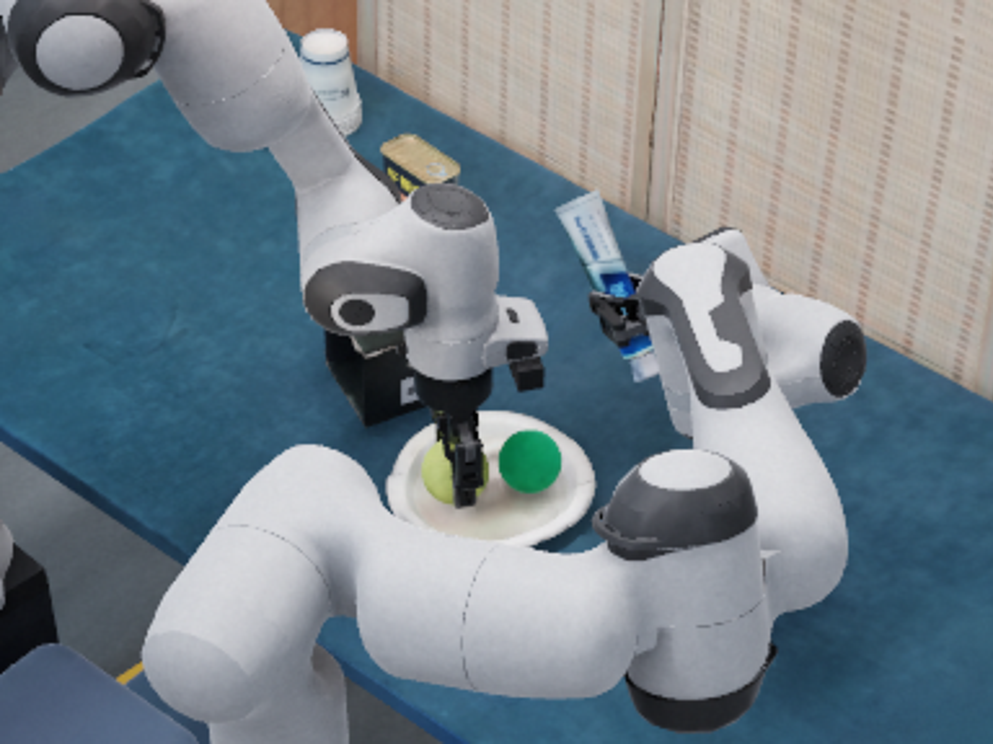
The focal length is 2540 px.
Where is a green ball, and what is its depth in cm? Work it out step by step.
Location: (533, 474)
Endpoints: (530, 428), (530, 493)
Size in pixels = 493 - 428 = 65 px
Actual size ≈ 6.3 cm
Depth = focal length * actual size / size in pixels = 2540 * 6.3 / 65 = 246.2 cm
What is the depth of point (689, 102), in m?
2.77
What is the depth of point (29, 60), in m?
1.98
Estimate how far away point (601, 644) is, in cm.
180.4
